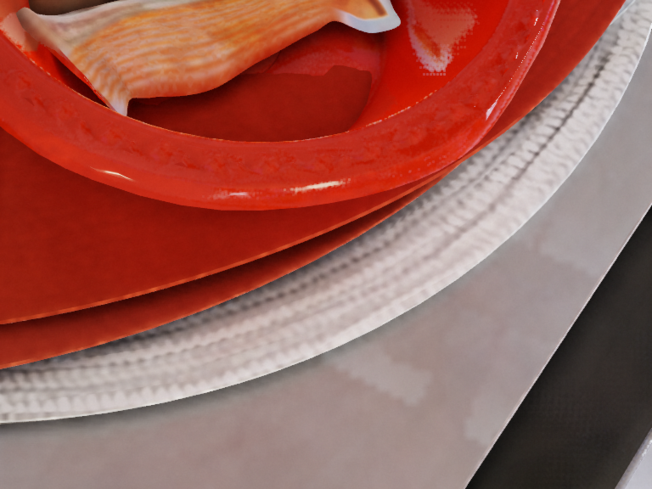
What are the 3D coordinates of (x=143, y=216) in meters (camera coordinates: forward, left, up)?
(0.440, 0.040, 0.006)

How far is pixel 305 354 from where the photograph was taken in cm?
44.3

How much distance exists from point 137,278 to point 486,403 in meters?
0.08

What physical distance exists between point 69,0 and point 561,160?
0.400 feet

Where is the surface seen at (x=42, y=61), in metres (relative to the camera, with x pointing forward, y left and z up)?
(0.444, 0.062, 0.040)

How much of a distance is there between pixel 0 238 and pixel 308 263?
67mm

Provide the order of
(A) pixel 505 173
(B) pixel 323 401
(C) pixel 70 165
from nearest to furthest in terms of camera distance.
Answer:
1. (C) pixel 70 165
2. (B) pixel 323 401
3. (A) pixel 505 173

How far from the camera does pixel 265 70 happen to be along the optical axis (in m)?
0.47

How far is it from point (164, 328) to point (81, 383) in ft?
0.07

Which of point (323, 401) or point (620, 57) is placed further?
point (620, 57)

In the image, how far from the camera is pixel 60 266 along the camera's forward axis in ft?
1.42

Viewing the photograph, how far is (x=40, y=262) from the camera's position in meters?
0.43

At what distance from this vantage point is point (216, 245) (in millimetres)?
437

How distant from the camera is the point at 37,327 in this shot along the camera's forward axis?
428 millimetres

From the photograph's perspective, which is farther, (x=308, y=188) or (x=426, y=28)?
(x=426, y=28)

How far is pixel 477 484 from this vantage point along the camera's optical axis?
1.449ft

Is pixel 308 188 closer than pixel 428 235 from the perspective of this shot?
Yes

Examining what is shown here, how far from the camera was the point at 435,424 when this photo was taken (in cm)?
44.2

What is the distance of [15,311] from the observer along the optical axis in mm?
426

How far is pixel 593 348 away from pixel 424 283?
42mm

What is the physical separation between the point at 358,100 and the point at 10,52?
95 mm

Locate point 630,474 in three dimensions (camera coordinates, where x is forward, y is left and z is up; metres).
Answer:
(0.448, -0.068, -0.051)

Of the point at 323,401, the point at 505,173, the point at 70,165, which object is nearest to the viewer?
the point at 70,165
